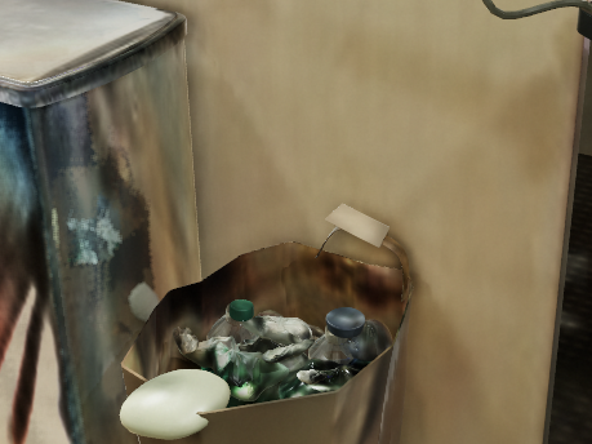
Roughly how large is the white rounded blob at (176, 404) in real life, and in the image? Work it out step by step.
Physical span ≈ 11.1 cm
Endpoints: (121, 423), (229, 387)
Span in pixels = √((229 - 121)² + (423 - 387)²) = 114 px
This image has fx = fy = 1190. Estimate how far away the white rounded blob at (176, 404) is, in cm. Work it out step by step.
Distance = focal length · physical span / span in pixels = 1190 · 11.1 / 114 = 115.9 cm
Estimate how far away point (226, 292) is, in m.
1.399
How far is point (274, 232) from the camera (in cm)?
144.1
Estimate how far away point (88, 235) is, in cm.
129.3
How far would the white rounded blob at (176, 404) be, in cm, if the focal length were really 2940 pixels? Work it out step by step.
Distance = focal length · physical span / span in pixels = 2940 · 11.1 / 114 = 286.3 cm
